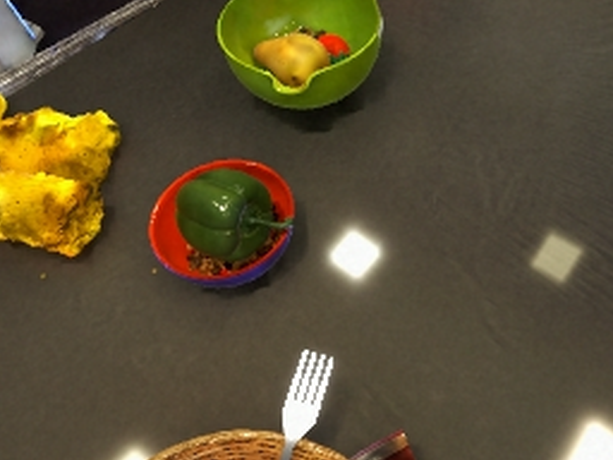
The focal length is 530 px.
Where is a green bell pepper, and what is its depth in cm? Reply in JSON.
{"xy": [214, 224], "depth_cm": 44.6}
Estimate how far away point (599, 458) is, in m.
0.409
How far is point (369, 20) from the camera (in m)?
0.633
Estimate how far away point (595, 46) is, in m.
0.671
